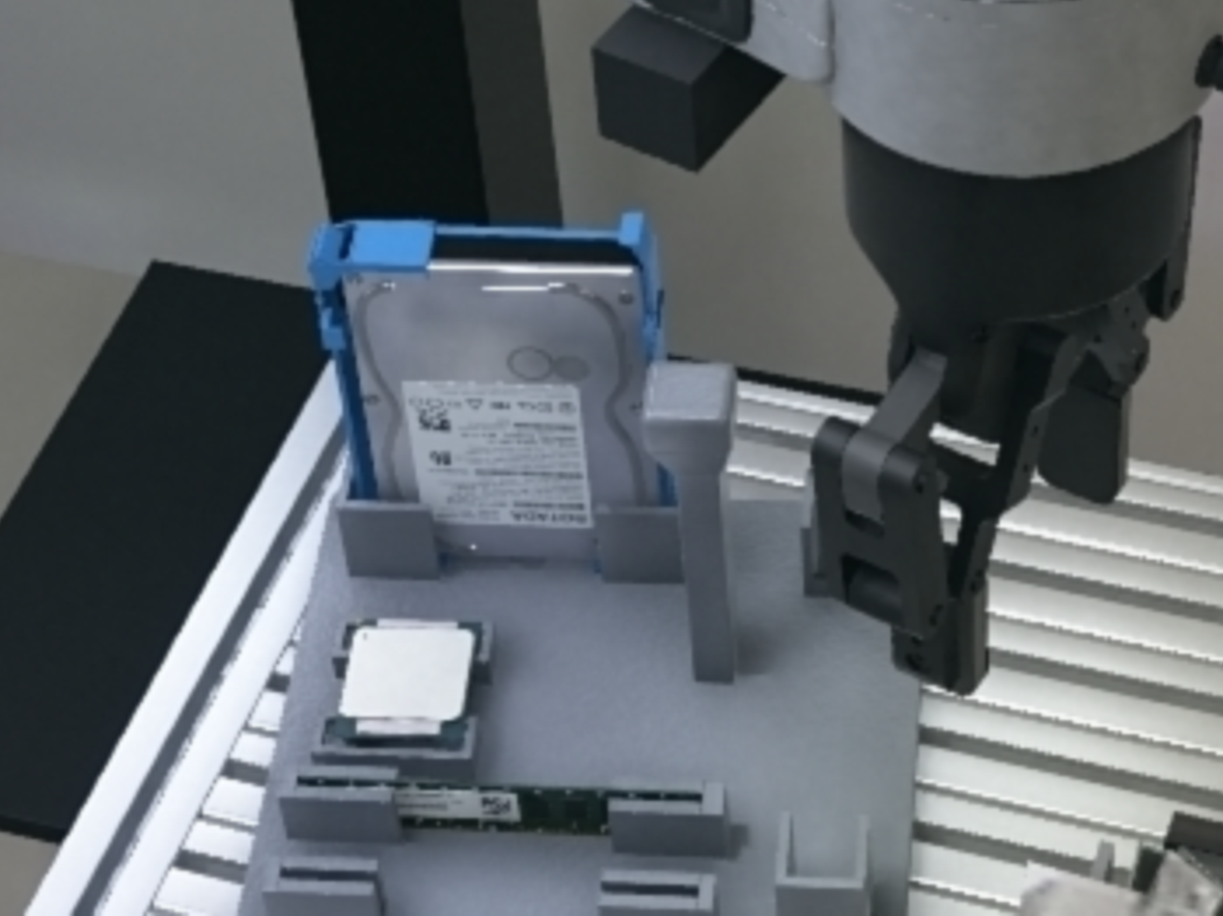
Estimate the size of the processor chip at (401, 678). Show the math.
Physical size ≈ 4.4 cm
Edges: (346, 675), (471, 684)
Size in pixels = √((471 - 346)² + (684 - 675)²) = 125 px
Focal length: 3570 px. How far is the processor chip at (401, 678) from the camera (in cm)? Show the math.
Distance from the camera = focal length · physical size / size in pixels = 3570 · 4.4 / 125 = 125.7 cm
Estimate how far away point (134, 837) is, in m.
1.238
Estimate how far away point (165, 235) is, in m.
2.569
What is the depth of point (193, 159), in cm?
250.3
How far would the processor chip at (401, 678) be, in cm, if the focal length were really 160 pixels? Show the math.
Distance from the camera = focal length · physical size / size in pixels = 160 · 4.4 / 125 = 5.6 cm
